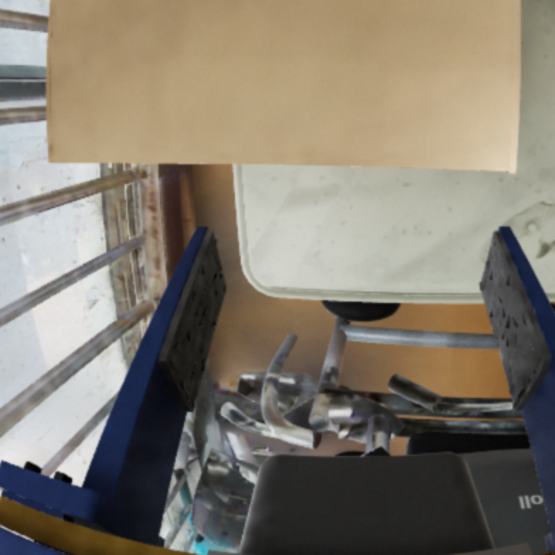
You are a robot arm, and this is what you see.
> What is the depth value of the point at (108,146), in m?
0.170 m.
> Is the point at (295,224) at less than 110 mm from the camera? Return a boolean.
False
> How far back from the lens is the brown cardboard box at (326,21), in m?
0.129 m.
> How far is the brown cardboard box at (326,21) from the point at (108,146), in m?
0.103 m.
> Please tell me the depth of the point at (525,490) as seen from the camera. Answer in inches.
12.5 in.
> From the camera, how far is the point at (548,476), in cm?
8.4 cm.
